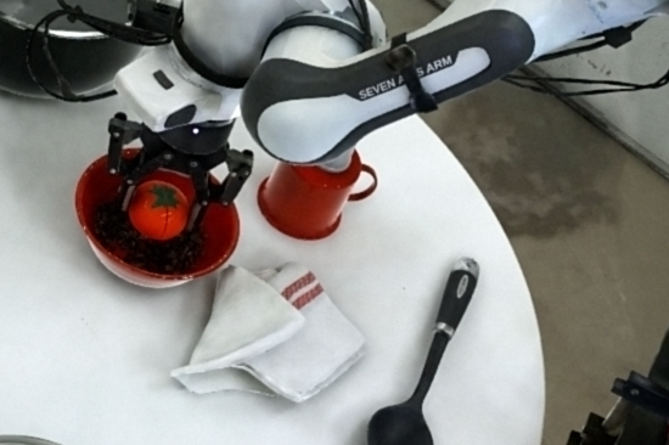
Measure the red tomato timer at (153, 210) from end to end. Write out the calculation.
Real span ≈ 5.7 cm
Opposite edges: (128, 210), (188, 210)
Apparent span = 188 - 128 = 60 px
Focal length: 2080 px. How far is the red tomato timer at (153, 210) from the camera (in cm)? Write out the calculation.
Depth = focal length * real span / apparent span = 2080 * 5.7 / 60 = 197.6 cm
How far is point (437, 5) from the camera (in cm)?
352.7
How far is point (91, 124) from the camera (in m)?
2.122
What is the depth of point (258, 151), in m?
2.176
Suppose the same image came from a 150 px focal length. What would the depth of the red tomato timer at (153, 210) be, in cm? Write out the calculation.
Depth = focal length * real span / apparent span = 150 * 5.7 / 60 = 14.2 cm
